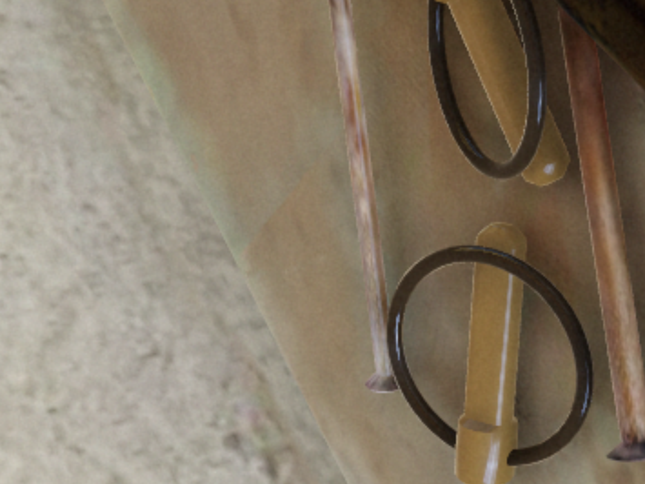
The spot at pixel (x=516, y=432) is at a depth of 359 mm.
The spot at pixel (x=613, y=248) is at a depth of 323 mm.
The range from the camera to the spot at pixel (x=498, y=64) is 333 mm.
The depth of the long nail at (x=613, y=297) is 323 mm.
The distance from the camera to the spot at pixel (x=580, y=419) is 343 mm.
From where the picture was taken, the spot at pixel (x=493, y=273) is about 347 mm away.
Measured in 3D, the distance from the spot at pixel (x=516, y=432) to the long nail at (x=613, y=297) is 48 mm.
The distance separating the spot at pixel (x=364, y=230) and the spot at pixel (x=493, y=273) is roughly 38 mm.
